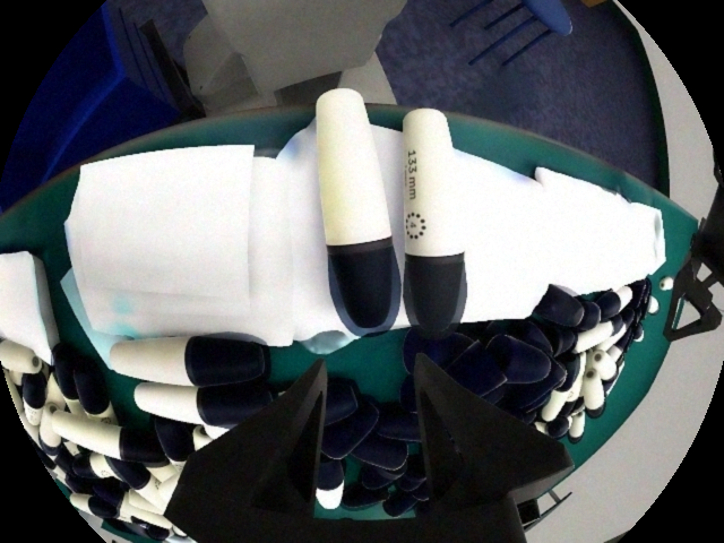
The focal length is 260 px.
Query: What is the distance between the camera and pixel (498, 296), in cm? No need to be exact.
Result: 19 cm
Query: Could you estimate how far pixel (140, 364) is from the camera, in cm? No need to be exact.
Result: 13 cm
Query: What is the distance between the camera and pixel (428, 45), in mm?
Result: 764 mm
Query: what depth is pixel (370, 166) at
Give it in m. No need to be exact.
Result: 0.12 m
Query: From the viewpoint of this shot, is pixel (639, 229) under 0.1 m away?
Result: no
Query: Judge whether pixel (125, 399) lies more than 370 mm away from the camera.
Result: no
